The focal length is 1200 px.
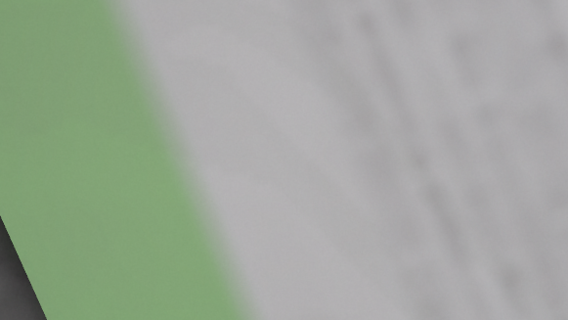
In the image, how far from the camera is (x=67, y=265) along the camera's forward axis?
0.136 metres

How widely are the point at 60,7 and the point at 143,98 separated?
0.013m

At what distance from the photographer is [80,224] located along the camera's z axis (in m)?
0.135

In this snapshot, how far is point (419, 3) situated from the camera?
0.126 m

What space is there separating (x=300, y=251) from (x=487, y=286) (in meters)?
0.021

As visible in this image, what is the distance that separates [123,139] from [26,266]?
0.019m

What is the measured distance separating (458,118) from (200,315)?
3.6cm

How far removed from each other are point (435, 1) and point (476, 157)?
0.057 feet

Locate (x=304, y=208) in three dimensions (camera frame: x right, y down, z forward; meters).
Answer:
(0.002, 0.005, 0.132)

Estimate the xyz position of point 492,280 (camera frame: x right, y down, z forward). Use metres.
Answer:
(0.023, 0.013, 0.132)

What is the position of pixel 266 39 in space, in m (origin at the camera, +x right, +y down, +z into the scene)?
(-0.002, -0.013, 0.128)

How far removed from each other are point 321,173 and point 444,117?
0.57 inches

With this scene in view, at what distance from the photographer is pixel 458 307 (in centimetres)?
13.2

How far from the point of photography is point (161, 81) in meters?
0.130

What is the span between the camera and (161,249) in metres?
0.134

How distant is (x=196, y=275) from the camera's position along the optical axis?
0.442ft

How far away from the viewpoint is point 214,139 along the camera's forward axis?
0.430 ft

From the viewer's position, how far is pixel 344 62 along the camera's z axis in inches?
5.03
